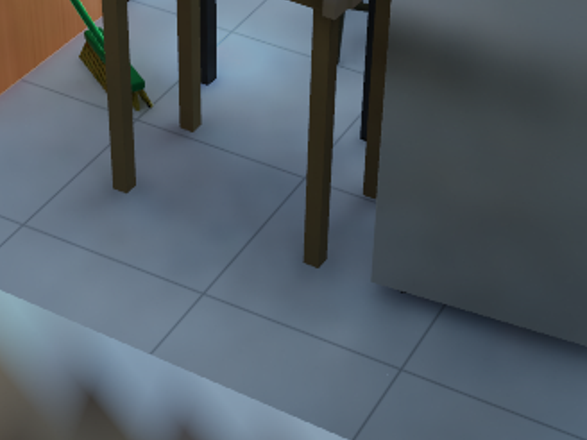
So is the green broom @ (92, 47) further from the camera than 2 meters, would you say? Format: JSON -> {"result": true}
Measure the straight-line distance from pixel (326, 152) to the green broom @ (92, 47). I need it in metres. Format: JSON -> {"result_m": 0.95}
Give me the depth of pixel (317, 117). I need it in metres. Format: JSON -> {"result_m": 2.99}
